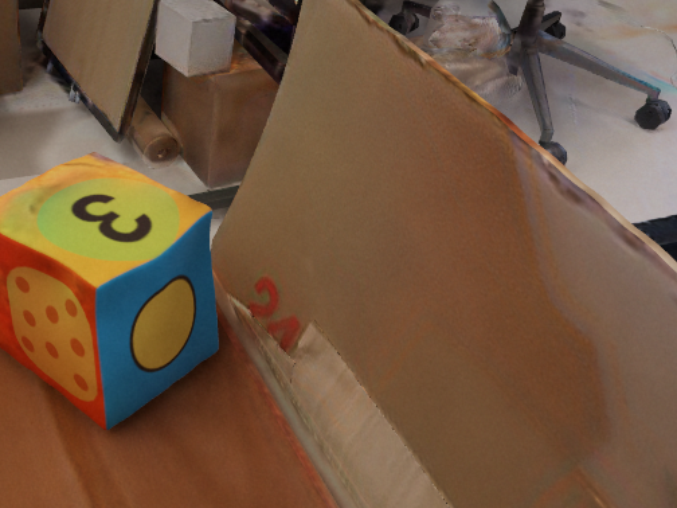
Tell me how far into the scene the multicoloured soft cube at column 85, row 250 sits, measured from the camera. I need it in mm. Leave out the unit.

360

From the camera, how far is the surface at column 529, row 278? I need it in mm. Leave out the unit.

326

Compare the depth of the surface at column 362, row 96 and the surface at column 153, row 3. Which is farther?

surface at column 153, row 3

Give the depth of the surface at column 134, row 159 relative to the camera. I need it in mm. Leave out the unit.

1873

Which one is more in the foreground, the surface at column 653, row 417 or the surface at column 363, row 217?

surface at column 653, row 417

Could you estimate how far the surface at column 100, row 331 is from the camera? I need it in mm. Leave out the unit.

362

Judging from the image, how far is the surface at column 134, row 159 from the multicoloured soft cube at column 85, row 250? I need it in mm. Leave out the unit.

1561

